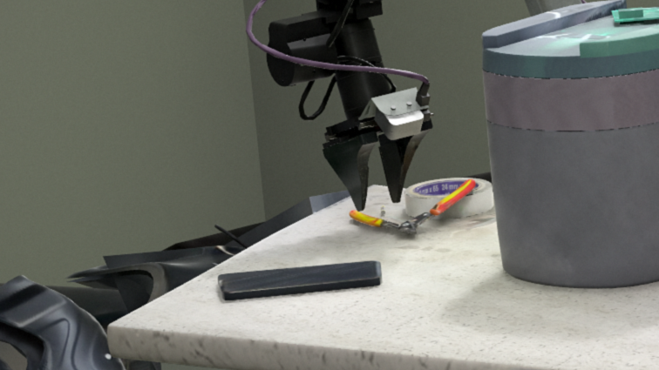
front-most of the green circuit board at <637, 13>, the spot at pixel <325, 195>	the green circuit board at <637, 13>
front-most of the spot at pixel <318, 260>, the spot at pixel <644, 330>	the spot at pixel <644, 330>
estimated 3D distance, the spot at pixel <415, 299> to the green circuit board at <637, 13>	38 centimeters
3D distance between the black smartphone at <241, 281> and the spot at pixel <325, 195>	123 centimeters
dist the spot at pixel <574, 218> to the spot at pixel <293, 354>	32 centimeters
measured distance the spot at pixel <366, 287> to the spot at pixel <318, 260>	14 centimeters
